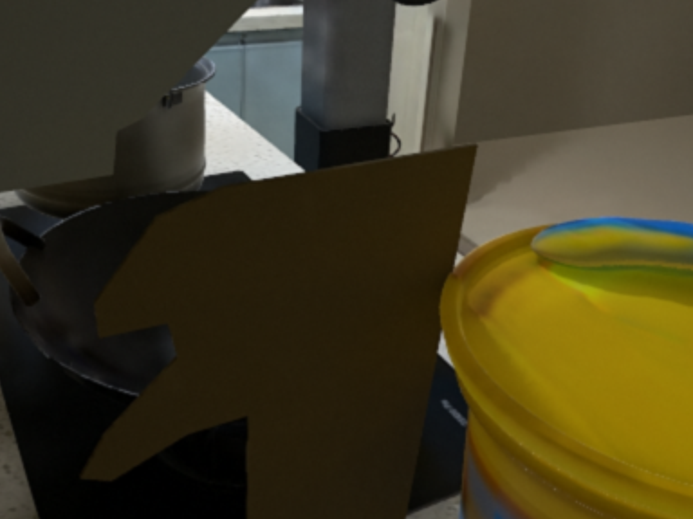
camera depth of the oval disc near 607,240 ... 549 millimetres
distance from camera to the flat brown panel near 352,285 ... 490 millimetres
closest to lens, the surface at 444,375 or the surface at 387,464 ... the surface at 387,464
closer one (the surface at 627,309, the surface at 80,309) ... the surface at 627,309
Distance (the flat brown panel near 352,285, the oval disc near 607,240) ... 185 millimetres
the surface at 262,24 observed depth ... 2336 millimetres
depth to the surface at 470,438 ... 520 millimetres
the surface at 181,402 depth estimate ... 467 millimetres
